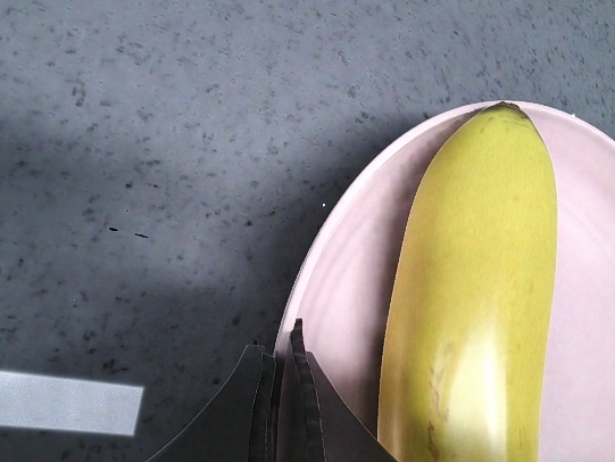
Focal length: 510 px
Judging by eye, the banana at (462,382) is 0.12 meters from the camera.
Judging by eye, the point at (183,189) is 0.16 meters from the camera.
Judging by eye, the point at (338,27) is 0.19 meters from the camera.
Judging by eye, the point at (301,159) is 0.18 meters from the camera.
Judging by eye, the point at (175,382) is 0.15 meters from the camera.
